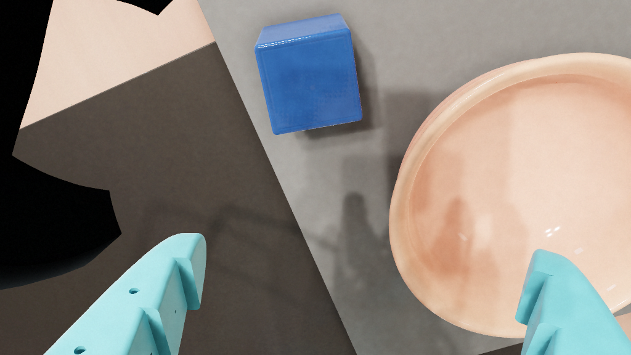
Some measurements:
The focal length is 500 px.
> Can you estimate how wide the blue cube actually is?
2.8 centimetres.
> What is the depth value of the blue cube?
15.0 centimetres.
